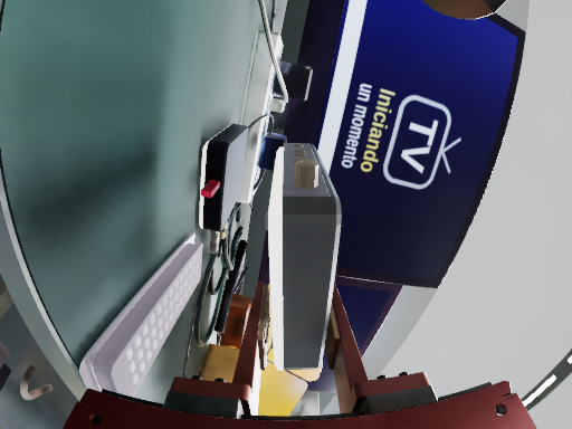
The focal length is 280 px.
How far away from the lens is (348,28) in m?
0.42

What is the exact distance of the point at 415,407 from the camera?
6.1 cm

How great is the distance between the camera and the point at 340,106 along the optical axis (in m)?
0.49

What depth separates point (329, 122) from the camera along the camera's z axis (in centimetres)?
50.4

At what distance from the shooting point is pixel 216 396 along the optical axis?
7.0 centimetres

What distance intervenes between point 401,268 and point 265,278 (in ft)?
1.18

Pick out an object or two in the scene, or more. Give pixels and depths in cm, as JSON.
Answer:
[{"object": "white power cable", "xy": [261, 2], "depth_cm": 28.1}, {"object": "grey remote control", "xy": [130, 350], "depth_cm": 12.3}, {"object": "black set-top box", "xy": [228, 165], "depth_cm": 27.5}]

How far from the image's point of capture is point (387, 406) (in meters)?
0.07

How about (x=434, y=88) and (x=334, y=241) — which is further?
(x=434, y=88)

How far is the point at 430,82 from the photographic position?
17.74 inches

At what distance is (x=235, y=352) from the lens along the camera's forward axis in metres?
0.47

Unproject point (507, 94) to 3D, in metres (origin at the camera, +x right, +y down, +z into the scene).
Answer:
(0.493, -0.267, 0.436)

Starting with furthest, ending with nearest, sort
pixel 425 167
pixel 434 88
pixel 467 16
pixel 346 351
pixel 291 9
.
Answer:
pixel 291 9
pixel 425 167
pixel 434 88
pixel 467 16
pixel 346 351

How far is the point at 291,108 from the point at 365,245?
343 mm

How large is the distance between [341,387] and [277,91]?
42.5cm

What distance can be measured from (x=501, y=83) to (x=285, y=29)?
56.2 cm

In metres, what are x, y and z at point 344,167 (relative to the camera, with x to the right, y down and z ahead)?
(0.117, -0.095, 0.541)

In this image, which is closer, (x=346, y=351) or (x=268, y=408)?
(x=346, y=351)
